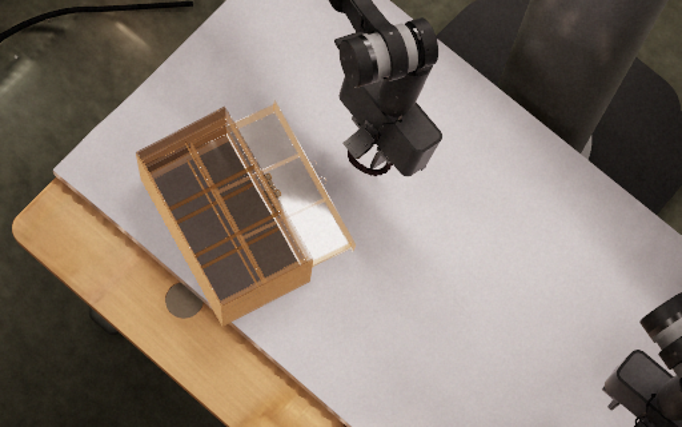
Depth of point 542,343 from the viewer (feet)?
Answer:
6.7 feet.
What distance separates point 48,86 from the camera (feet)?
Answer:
9.0 feet.
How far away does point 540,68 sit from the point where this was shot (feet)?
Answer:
7.5 feet.
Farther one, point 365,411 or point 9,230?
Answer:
Point 9,230.
